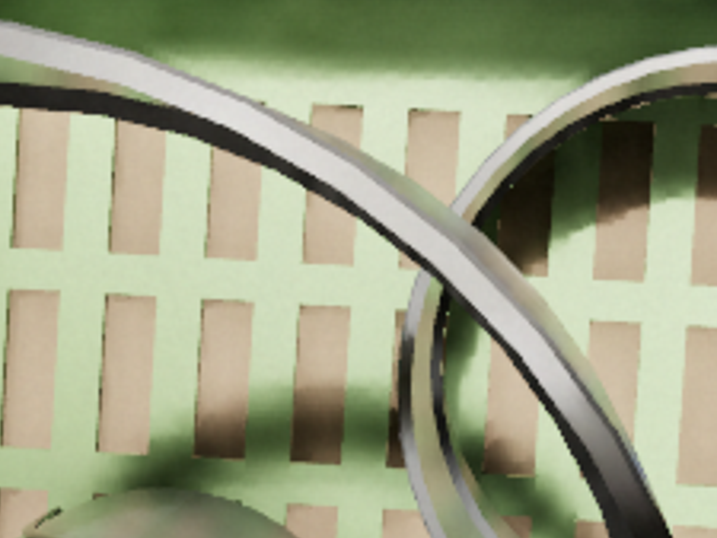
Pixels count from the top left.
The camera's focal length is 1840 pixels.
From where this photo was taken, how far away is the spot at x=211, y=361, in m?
0.326 meters from the camera.

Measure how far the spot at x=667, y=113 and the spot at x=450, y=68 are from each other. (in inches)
I'd say 1.5 inches.

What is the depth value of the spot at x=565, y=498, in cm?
Estimated at 31.7 centimeters.

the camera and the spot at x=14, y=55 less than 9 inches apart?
Yes.

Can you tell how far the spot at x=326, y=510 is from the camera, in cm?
It's 32.5 centimeters away.

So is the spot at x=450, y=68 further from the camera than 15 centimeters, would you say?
Yes.

